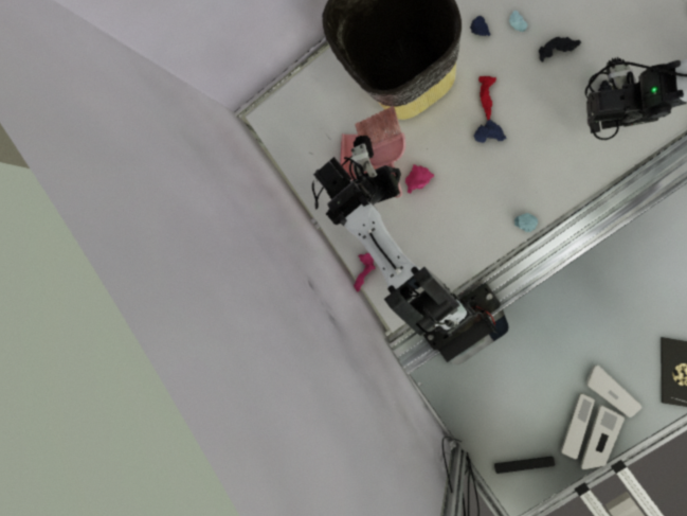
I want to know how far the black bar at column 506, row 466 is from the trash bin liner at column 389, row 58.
~106 centimeters

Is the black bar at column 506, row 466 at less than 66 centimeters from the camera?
no

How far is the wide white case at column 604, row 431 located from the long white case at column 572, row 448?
~9 centimeters

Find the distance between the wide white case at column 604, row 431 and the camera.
~127 centimeters

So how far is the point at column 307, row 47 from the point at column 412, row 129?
~36 centimeters

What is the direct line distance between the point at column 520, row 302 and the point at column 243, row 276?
~76 centimeters

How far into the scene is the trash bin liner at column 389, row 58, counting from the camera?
~143 centimeters

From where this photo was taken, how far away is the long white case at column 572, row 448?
~129 centimeters

